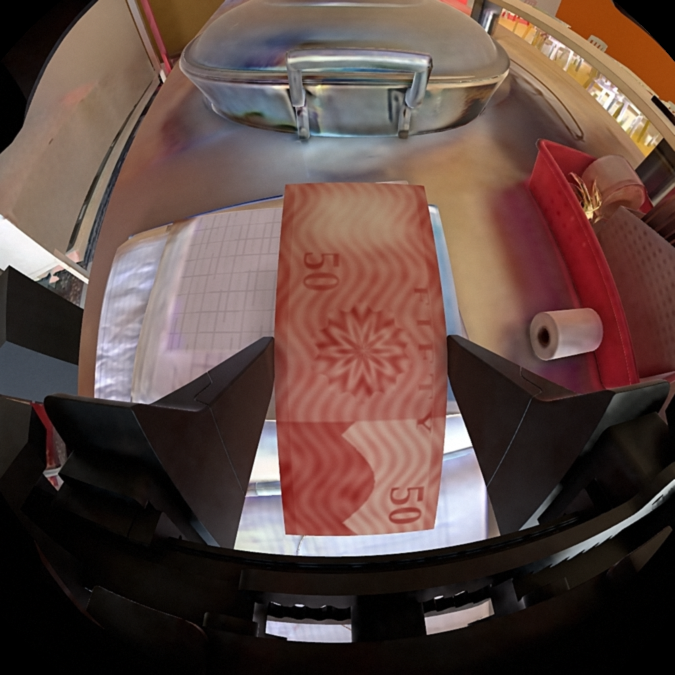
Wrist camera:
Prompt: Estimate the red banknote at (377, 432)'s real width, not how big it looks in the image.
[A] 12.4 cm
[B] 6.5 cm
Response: [B] 6.5 cm

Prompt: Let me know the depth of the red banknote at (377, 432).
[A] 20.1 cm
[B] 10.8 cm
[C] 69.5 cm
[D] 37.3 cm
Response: [B] 10.8 cm

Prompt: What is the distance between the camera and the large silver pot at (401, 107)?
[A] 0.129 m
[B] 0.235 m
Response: [B] 0.235 m

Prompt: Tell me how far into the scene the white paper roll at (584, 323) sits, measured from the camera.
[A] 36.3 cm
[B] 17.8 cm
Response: [B] 17.8 cm

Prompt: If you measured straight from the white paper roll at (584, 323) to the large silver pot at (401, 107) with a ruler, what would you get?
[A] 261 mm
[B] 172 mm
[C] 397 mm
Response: [A] 261 mm

